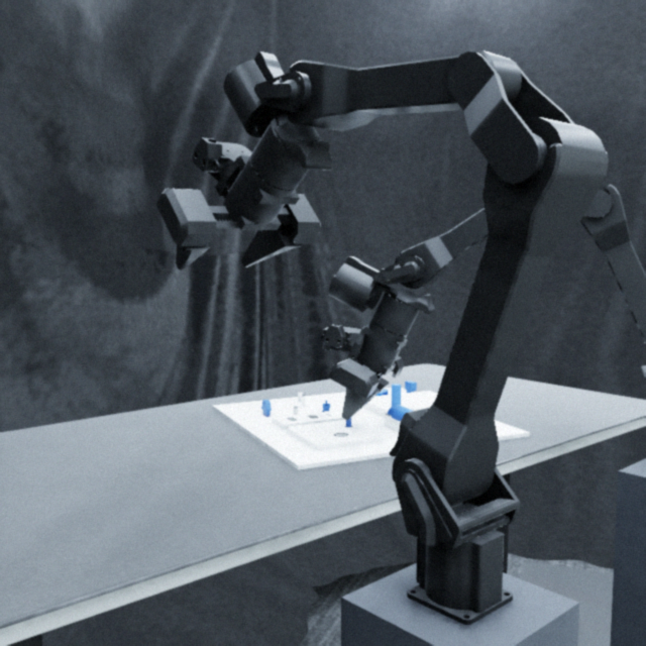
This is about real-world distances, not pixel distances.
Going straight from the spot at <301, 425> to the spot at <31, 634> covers 57 cm.
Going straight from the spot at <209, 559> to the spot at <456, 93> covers 47 cm.
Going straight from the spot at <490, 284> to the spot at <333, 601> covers 179 cm.
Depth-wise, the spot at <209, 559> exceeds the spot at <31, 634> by 9 cm.
